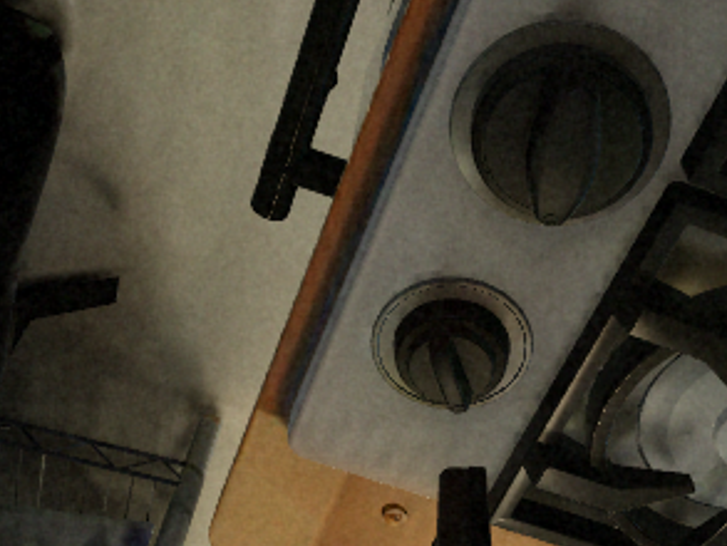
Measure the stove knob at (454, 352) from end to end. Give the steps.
Real span ≈ 3.6 cm
Opposite edges: (399, 325), (503, 377)
Apparent span = √((503 - 399)² + (377 - 325)²) = 116 px
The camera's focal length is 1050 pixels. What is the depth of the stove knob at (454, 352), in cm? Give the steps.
Distance from the camera = focal length × real span / apparent span = 1050 × 3.6 / 116 = 32.6 cm
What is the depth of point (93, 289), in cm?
104.1
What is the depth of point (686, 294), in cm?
30.8
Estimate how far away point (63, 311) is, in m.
1.06
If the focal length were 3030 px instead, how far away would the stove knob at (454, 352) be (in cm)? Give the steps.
Distance from the camera = focal length × real span / apparent span = 3030 × 3.6 / 116 = 94.0 cm
